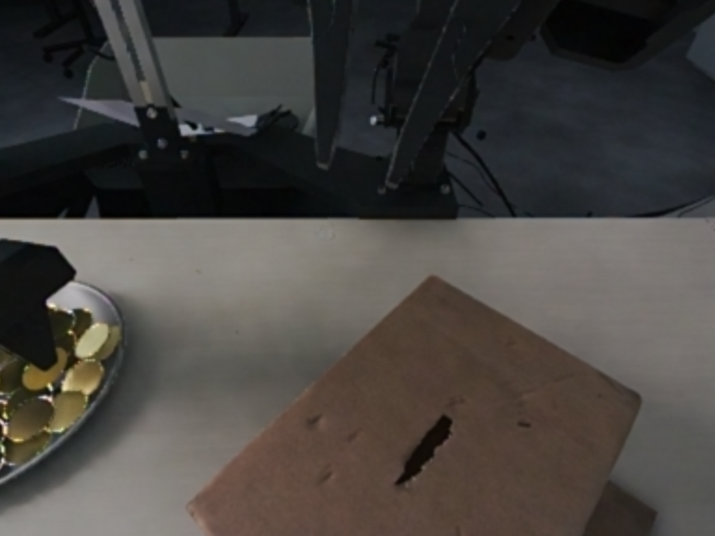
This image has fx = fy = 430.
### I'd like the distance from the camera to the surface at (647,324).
39.4 centimetres

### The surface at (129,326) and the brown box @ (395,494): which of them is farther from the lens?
the surface at (129,326)

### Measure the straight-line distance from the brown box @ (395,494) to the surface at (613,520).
17.7 centimetres

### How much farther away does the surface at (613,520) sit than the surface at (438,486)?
8.1 centimetres

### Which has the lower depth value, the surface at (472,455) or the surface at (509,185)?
the surface at (472,455)

